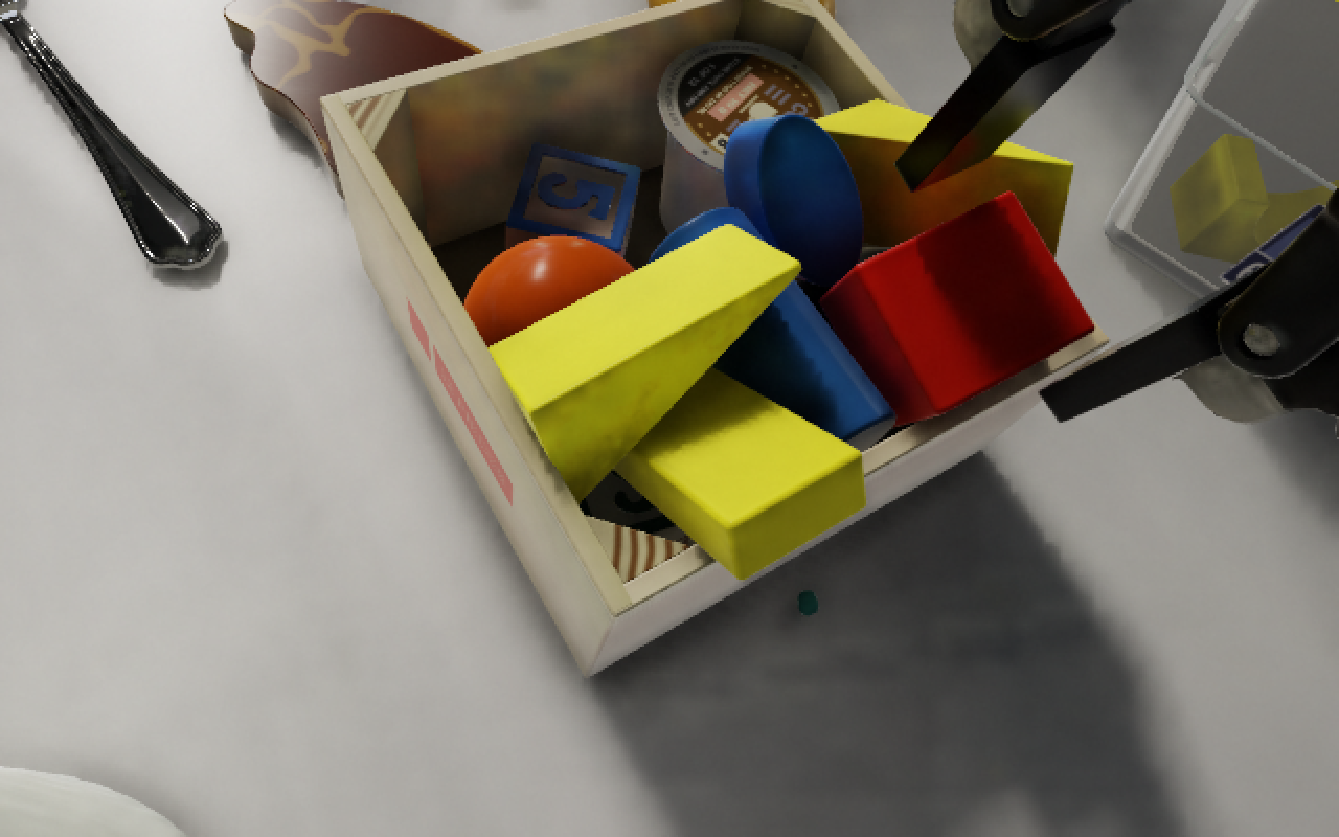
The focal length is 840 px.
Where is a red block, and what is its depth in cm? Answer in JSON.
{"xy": [1009, 298], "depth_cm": 16.8}
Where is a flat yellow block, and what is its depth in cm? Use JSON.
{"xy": [758, 459], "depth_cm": 15.1}
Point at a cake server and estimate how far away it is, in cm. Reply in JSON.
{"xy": [185, 222], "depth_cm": 23.3}
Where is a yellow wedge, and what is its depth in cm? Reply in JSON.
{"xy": [607, 371], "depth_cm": 15.2}
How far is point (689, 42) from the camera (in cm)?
22.8
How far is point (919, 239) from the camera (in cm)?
16.8
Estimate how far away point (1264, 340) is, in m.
0.112
